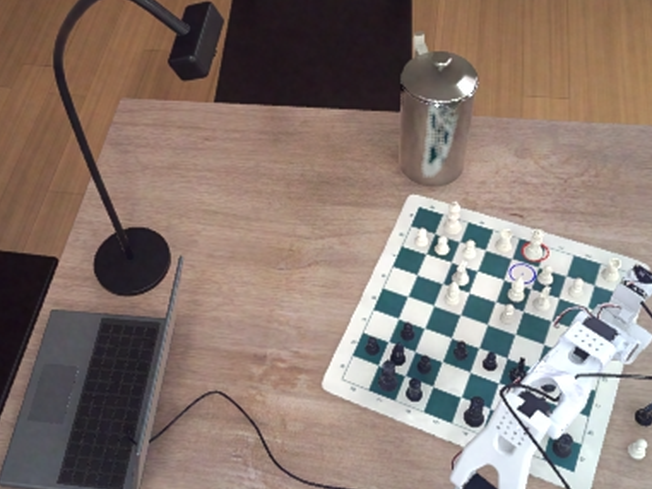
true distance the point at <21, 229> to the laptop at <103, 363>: 1.19 m
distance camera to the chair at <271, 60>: 1.93 m
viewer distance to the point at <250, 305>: 1.28 m
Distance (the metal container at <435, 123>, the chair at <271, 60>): 0.77 m
